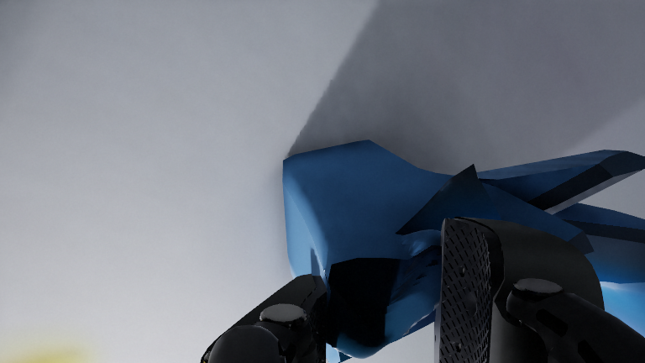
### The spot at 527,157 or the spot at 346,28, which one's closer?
The spot at 346,28.

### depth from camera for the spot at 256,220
0.195 m.

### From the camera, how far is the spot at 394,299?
0.122 m.

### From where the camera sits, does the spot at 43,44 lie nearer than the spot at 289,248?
Yep.

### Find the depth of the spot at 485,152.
0.244 m.

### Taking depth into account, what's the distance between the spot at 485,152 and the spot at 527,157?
0.030 m.

